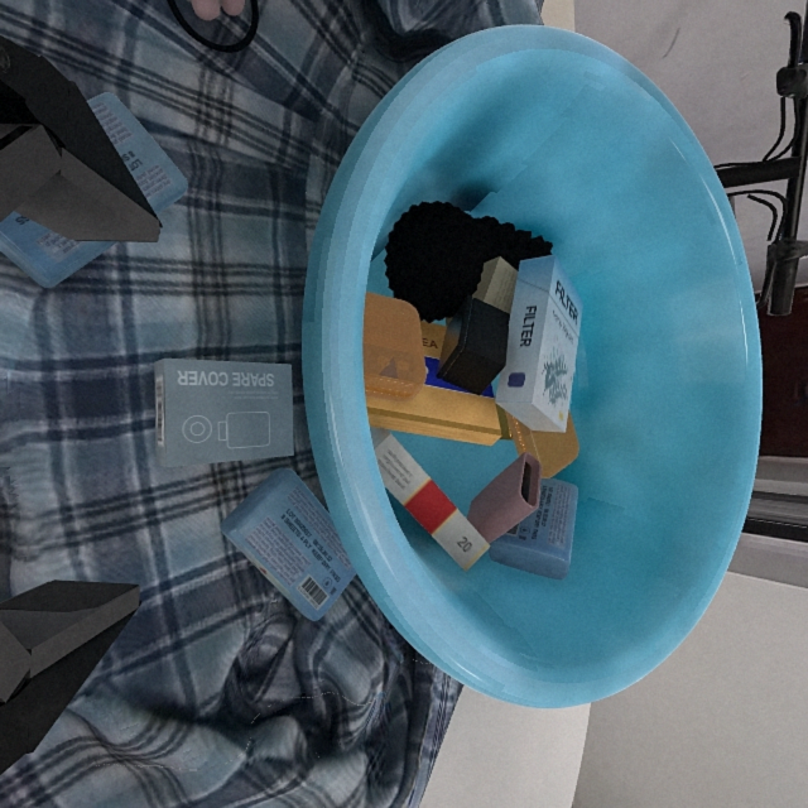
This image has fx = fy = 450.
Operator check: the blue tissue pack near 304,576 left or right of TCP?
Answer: right
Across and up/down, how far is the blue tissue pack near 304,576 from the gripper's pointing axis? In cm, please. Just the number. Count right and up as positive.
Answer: 3.1, -8.4
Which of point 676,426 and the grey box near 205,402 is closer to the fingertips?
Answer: grey box near 205,402
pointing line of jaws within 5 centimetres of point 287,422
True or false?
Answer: True.
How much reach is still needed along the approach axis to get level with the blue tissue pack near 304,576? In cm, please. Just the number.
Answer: 8.8
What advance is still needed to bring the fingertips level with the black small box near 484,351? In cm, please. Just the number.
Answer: 8.6
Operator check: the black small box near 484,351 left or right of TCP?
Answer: right
